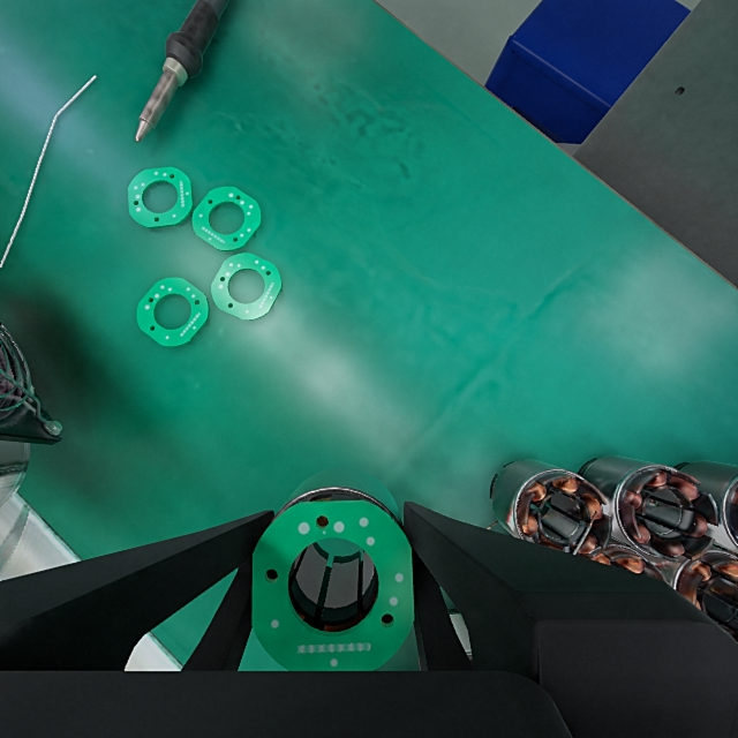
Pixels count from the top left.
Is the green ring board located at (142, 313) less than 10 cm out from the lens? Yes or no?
no

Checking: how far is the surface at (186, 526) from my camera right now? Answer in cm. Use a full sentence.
The distance between the camera and the surface at (186, 526) comes out to 18.0 cm.

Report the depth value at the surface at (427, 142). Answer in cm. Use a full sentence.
Looking through the camera, the surface at (427, 142) is about 21.1 cm away.

